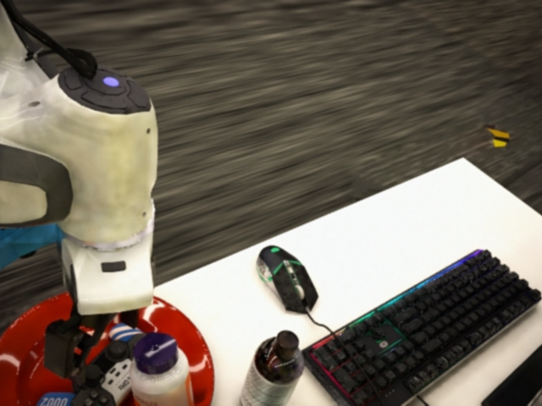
The depth gap between the black keyboard @ column 406, row 365 and the farther point column 179, row 254 is 43 inches.
The depth gap between point column 26, row 100 and the farther black mouse @ column 282, row 276 is 17 inches.
The depth gap between point column 55, row 96 and the farther point column 288, row 229 is 65 inches.
The depth gap between point column 168, row 341 and the farther point column 492, row 304 is 11 inches.
Point column 216, row 216 sits 81 inches from the camera.
Taking depth into account, the black keyboard @ column 406, row 365 and point column 492, row 304 are 8 inches apart.
